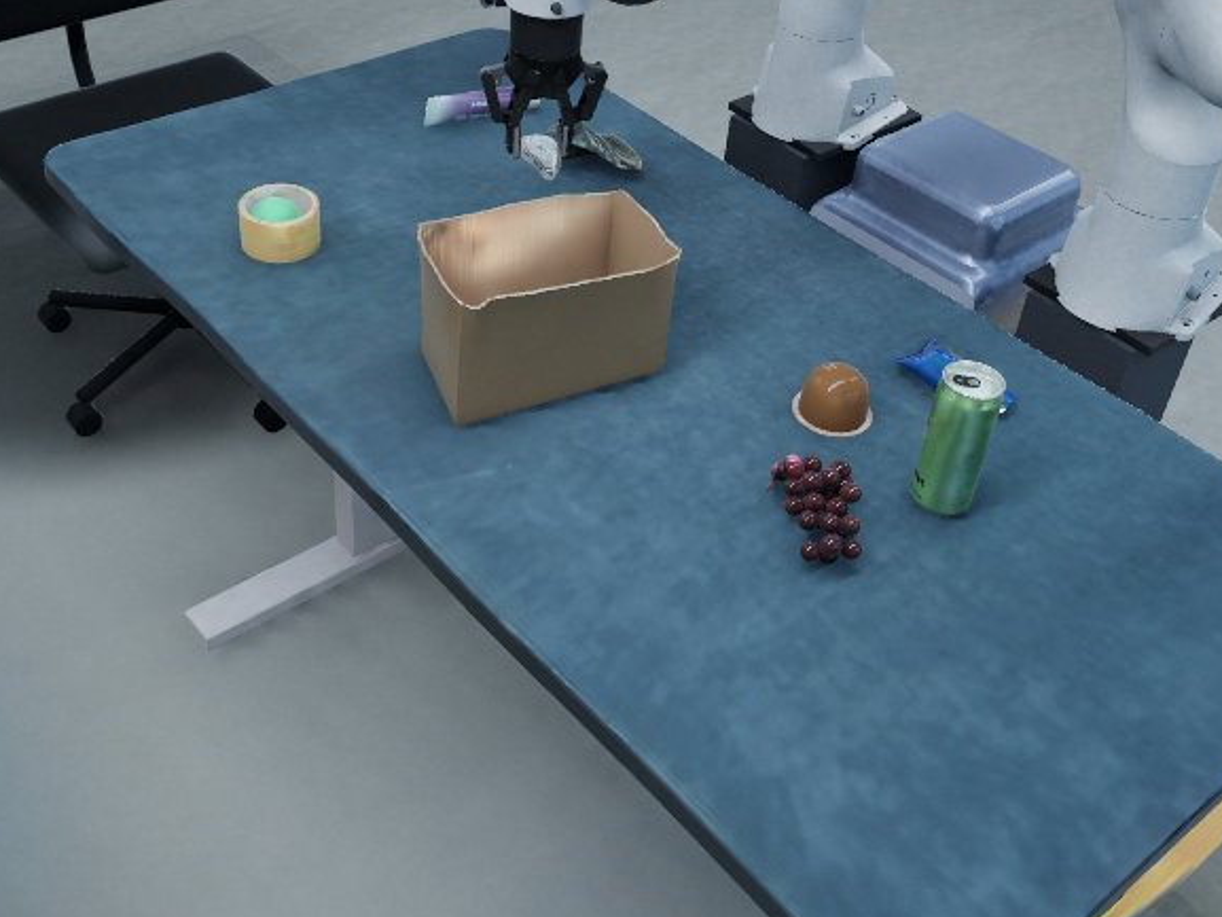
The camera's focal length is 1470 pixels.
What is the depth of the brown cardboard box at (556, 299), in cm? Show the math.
True size ≈ 26.2 cm
Edge pixels: (421, 328), (675, 274)
Apparent size = √((675 − 421)² + (328 − 274)²) = 260 px
Depth = focal length × true size ÷ apparent size = 1470 × 26.2 ÷ 260 = 148.1 cm
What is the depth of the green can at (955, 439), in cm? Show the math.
True size ≈ 14.9 cm
Edge pixels: (933, 512), (980, 362)
Apparent size = √((980 − 933)² + (512 − 362)²) = 157 px
Depth = focal length × true size ÷ apparent size = 1470 × 14.9 ÷ 157 = 139.5 cm
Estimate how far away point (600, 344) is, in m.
1.46
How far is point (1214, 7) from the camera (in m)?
1.39
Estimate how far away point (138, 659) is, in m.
2.15
